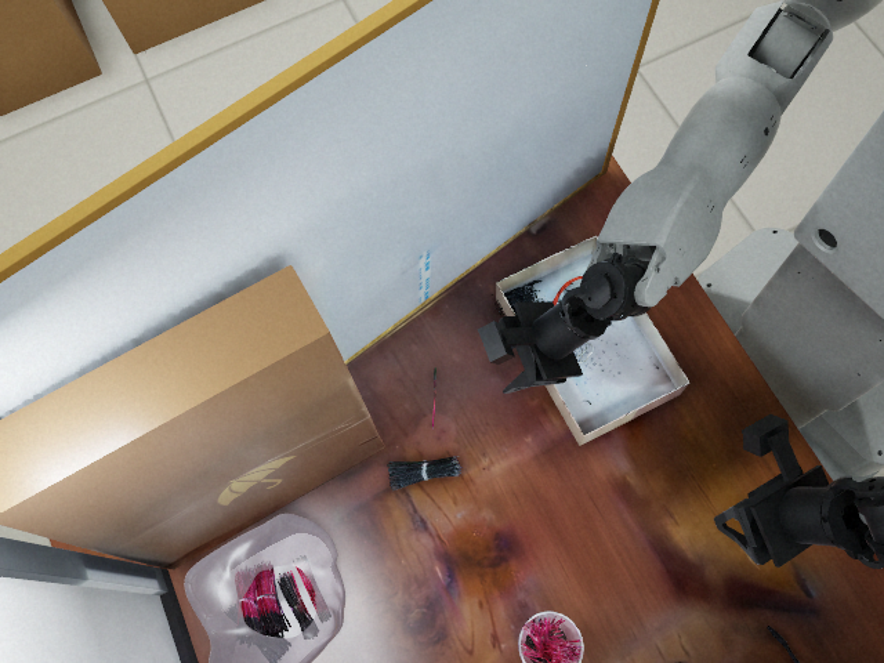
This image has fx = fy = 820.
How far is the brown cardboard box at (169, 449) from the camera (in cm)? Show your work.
Real span ≈ 31.6 cm
Endpoints: (20, 530), (342, 358)
Span in pixels = √((342 − 20)² + (530 − 358)²) = 365 px
Depth = focal length × real span ÷ span in pixels = 820 × 31.6 ÷ 365 = 71.0 cm
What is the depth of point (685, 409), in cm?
112.0
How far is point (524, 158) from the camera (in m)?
1.009
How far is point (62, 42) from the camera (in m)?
2.148
